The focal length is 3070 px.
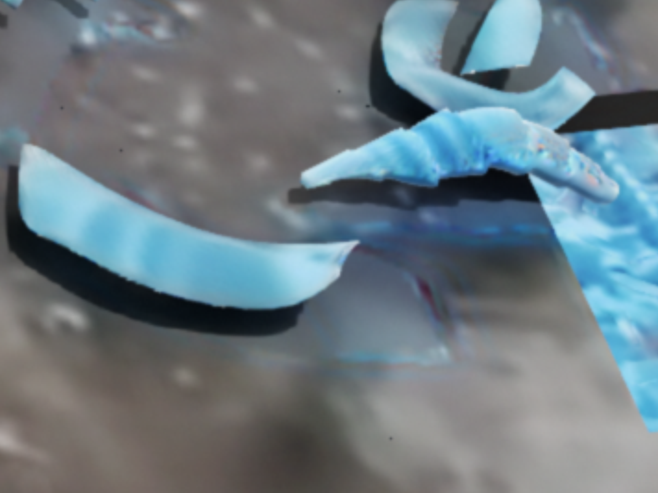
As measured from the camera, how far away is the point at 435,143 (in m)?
0.436

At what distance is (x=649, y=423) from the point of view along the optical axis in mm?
1076

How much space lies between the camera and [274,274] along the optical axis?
0.422m

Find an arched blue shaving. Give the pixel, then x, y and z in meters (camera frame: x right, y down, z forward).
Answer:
(172, 252), at (-0.021, 0.001, 0.417)

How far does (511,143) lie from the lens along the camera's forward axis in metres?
0.438

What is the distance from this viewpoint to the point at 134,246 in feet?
1.362

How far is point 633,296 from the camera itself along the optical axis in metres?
1.117

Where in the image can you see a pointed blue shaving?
(483, 150)

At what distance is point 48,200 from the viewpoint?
16.45 inches

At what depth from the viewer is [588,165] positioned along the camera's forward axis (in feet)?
1.472

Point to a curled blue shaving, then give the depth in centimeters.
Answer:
(420, 54), 45.5 centimeters
